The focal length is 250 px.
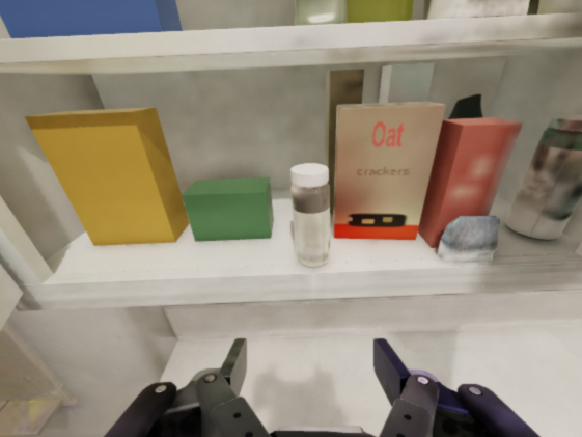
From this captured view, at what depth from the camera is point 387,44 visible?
21.8 centimetres

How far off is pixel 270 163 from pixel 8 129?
0.385 meters

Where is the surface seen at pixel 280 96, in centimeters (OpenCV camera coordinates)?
(-1.8, -23.8, 47.6)

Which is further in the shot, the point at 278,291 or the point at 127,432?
the point at 278,291

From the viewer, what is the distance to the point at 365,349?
774mm

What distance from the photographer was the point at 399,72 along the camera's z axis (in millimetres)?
399

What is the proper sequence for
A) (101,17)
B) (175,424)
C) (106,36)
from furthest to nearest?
(101,17) → (106,36) → (175,424)

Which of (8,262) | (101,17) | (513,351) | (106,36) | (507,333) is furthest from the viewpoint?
(507,333)

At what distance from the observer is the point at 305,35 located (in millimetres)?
216

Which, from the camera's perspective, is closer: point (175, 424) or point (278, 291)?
point (175, 424)

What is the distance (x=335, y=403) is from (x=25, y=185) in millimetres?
781

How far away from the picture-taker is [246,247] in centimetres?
37.0

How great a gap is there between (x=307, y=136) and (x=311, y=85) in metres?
0.094

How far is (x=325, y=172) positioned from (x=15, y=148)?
1.346 ft

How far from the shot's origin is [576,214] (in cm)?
33.7

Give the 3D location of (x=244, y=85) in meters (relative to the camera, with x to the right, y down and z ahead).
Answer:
(-0.087, -0.253, 0.468)

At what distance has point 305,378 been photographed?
0.711m

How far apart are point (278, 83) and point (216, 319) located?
69.2 cm

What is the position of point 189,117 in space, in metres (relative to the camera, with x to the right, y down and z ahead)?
(-0.202, -0.203, 0.498)

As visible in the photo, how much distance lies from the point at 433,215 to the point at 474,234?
52mm

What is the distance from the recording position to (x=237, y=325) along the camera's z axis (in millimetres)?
804

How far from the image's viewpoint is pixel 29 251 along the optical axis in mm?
313
